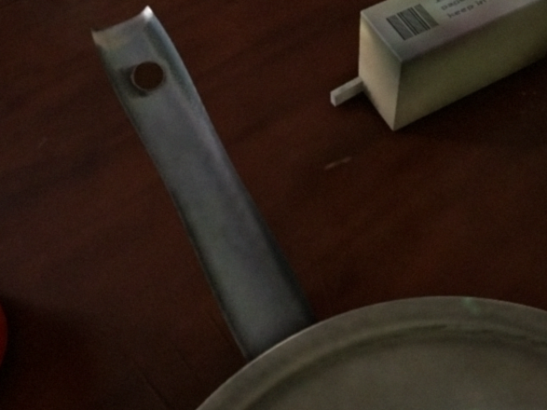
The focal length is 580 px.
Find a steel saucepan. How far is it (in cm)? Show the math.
Pixel: (225, 253)
Edges: (169, 195), (232, 164)
Size in the image = sqrt((232 - 169)^2 + (195 - 164)^2) = 70 px
True size ≈ 2.3 cm
Distance = focal length * true size / size in the image = 580 * 2.3 / 70 = 19.1 cm
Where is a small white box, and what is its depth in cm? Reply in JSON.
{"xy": [473, 6], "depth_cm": 27.4}
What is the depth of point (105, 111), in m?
0.316
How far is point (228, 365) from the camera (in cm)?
24.5
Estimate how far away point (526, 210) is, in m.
0.281
